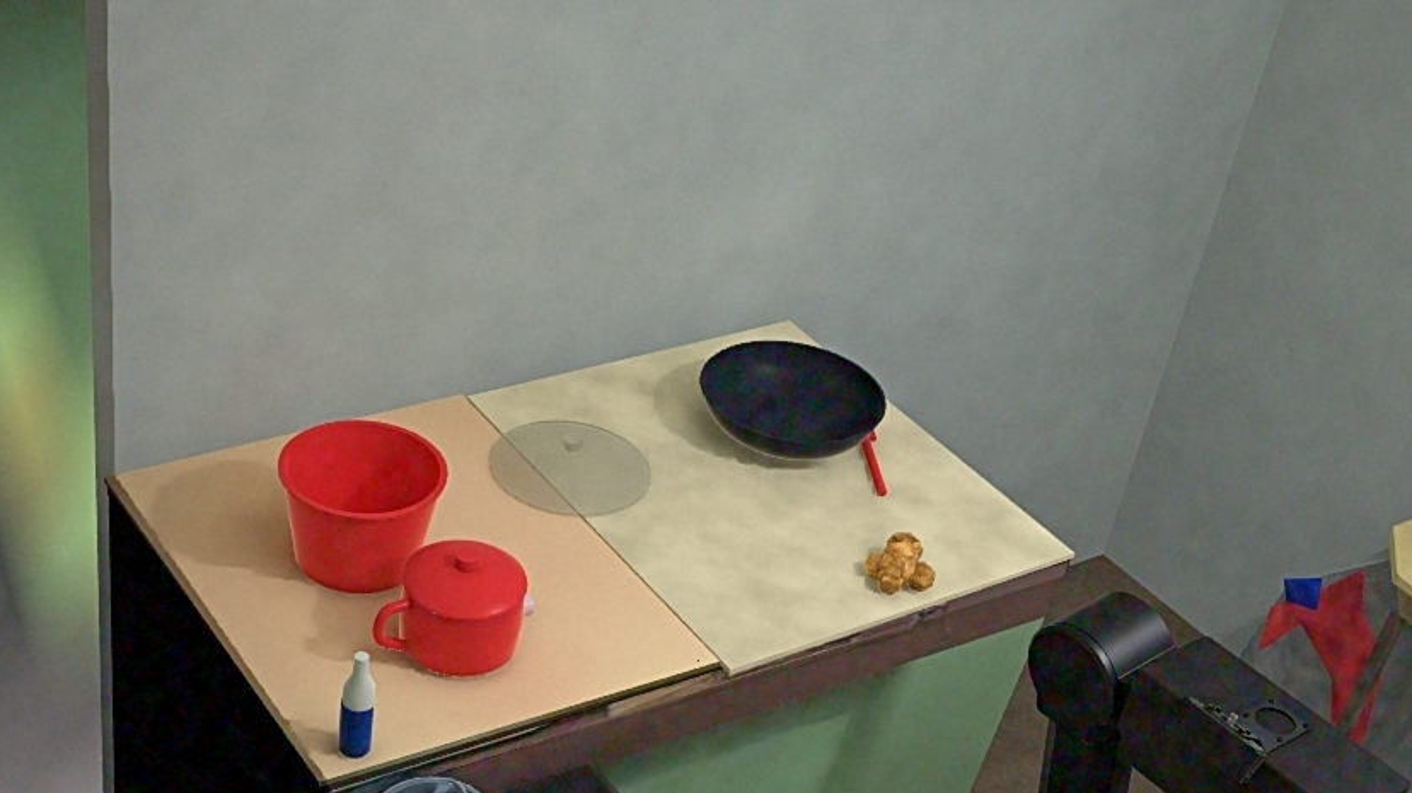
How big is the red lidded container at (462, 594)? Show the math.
Physical span: about 18.7 cm
Opposite edges: (428, 669), (488, 544)
Apparent span = sqrt((488 - 428)^2 + (669 - 544)^2) = 139 px
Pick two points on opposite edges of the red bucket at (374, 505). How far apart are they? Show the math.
Physical span: about 25.7 cm
Opposite edges: (363, 419), (363, 593)
Apparent span = 593 - 419 = 174 px
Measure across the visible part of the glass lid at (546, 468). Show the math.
Physical span: about 25.1 cm
Opposite edges: (489, 468), (649, 468)
Apparent span = 649 - 489 = 160 px
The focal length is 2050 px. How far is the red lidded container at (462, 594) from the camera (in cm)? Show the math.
Distance from the camera = focal length * physical span / apparent span = 2050 * 18.7 / 139 = 275.8 cm
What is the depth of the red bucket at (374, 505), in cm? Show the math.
Distance from the camera = focal length * physical span / apparent span = 2050 * 25.7 / 174 = 302.8 cm
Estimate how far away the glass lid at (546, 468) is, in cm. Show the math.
Distance from the camera = focal length * physical span / apparent span = 2050 * 25.1 / 160 = 321.6 cm
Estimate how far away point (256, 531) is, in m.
2.958
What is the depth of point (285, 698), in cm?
267.5
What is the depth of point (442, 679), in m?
2.741
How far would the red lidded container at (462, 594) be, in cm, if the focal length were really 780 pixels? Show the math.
Distance from the camera = focal length * physical span / apparent span = 780 * 18.7 / 139 = 104.9 cm
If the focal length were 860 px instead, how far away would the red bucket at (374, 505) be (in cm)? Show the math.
Distance from the camera = focal length * physical span / apparent span = 860 * 25.7 / 174 = 127.0 cm
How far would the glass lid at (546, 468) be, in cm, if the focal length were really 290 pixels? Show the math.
Distance from the camera = focal length * physical span / apparent span = 290 * 25.1 / 160 = 45.5 cm
